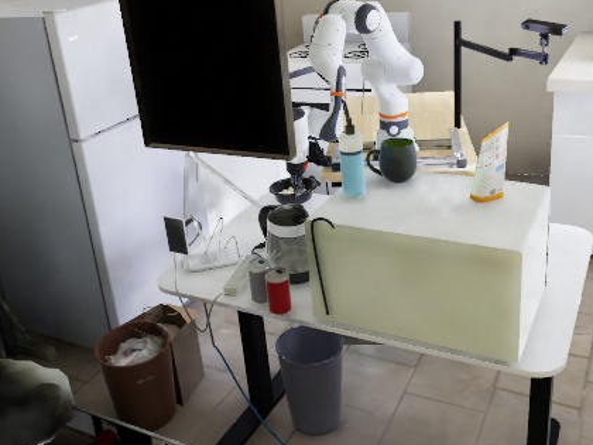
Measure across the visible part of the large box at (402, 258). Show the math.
Actual size ≈ 61.2 cm
Edges: (306, 248), (546, 275)
Size in pixels = √((546 - 306)² + (275 - 248)²) = 242 px
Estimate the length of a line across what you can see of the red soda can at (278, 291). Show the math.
Actual size ≈ 13.1 cm
Edges: (275, 267), (281, 314)
Size in pixels = √((281 - 275)² + (314 - 267)²) = 47 px
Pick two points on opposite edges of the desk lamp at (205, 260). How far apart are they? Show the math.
Actual size ≈ 18.0 cm
Edges: (180, 265), (235, 255)
Size in pixels = √((235 - 180)² + (265 - 255)²) = 56 px
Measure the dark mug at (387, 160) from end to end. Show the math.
Actual size ≈ 14.4 cm
Edges: (365, 160), (417, 160)
Size in pixels = 417 - 365 = 52 px
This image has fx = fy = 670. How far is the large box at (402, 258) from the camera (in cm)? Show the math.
Depth = focal length × actual size / size in pixels = 670 × 61.2 / 242 = 169.4 cm
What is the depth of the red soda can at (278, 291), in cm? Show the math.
Depth = focal length × actual size / size in pixels = 670 × 13.1 / 47 = 186.7 cm
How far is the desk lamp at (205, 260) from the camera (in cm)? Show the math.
Depth = focal length × actual size / size in pixels = 670 × 18.0 / 56 = 215.4 cm
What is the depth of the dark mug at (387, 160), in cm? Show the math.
Depth = focal length × actual size / size in pixels = 670 × 14.4 / 52 = 185.5 cm
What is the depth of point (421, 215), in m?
1.65
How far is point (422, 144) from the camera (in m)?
2.78
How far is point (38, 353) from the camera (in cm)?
301.5
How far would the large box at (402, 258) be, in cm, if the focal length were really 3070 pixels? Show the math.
Depth = focal length × actual size / size in pixels = 3070 × 61.2 / 242 = 776.4 cm
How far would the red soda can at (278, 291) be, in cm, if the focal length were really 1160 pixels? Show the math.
Depth = focal length × actual size / size in pixels = 1160 × 13.1 / 47 = 323.3 cm
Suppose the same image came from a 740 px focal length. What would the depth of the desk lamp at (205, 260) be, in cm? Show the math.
Depth = focal length × actual size / size in pixels = 740 × 18.0 / 56 = 237.9 cm
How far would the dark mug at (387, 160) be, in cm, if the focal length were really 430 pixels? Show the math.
Depth = focal length × actual size / size in pixels = 430 × 14.4 / 52 = 119.1 cm
